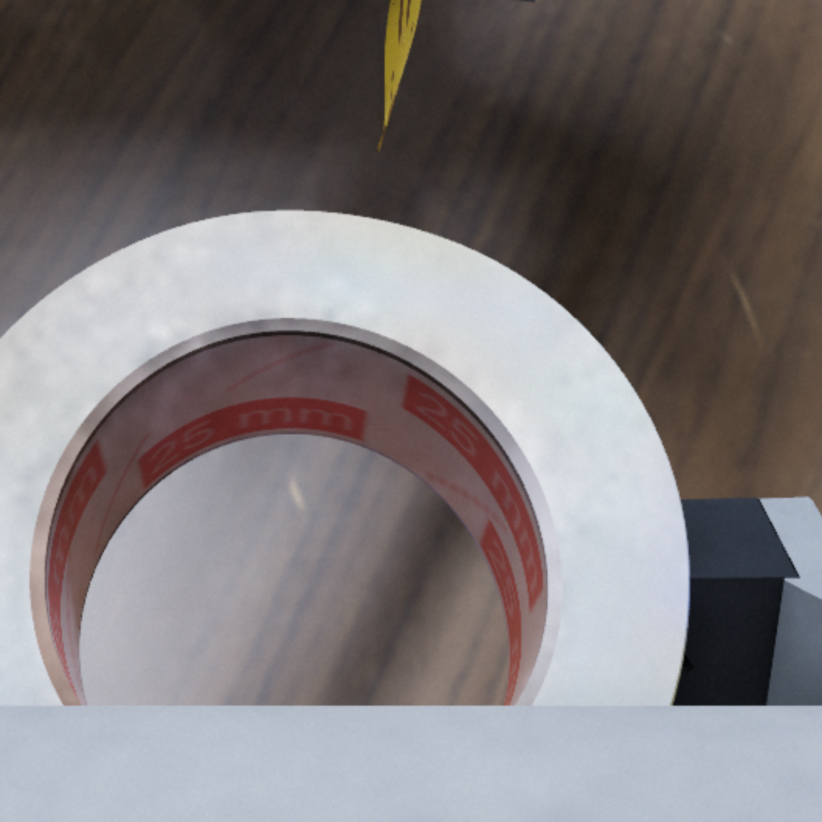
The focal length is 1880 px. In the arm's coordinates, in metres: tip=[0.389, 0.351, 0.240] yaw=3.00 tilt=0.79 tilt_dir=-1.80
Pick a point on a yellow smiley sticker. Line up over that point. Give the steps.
Yellow smiley sticker: pixel (397, 55)
Spot straight below the gripper: (195, 799)
Gap right in the picture ≈ 0.012 m
Gap up in the picture ≈ 0.055 m
Picture right, in the arm's axes = (cos(yaw), sin(yaw)) = (cos(3.00), sin(3.00)) = (-0.990, 0.141)
Picture up, in the arm's axes = (-sin(yaw), cos(yaw)) = (-0.141, -0.990)
Move = gap right × picture right + gap up × picture up = 0.012 × (-0.990, 0.141) + 0.055 × (-0.141, -0.990) = (-0.020, -0.053) m
New position = tip + move = (0.389, 0.351) + (-0.020, -0.053) = (0.369, 0.298) m
Length of the move = √((-0.020)² + (-0.053)²) = 0.057 m
Lined up already (within 0.02 m)? 0.057 ≥ 0.02, so no
